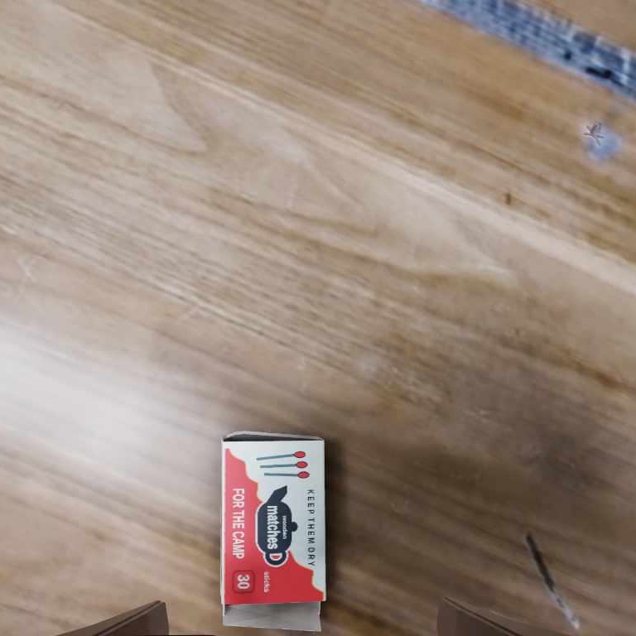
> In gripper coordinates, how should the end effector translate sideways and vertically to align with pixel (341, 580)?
1 centimeter to the right; 3 centimeters down
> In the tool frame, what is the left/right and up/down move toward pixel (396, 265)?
4 centimeters to the right; 7 centimeters up
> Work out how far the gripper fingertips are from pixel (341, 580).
5 centimeters
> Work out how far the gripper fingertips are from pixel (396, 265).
12 centimeters
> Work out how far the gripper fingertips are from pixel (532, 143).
19 centimeters
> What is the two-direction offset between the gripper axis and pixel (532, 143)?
9 centimeters to the right; 11 centimeters up
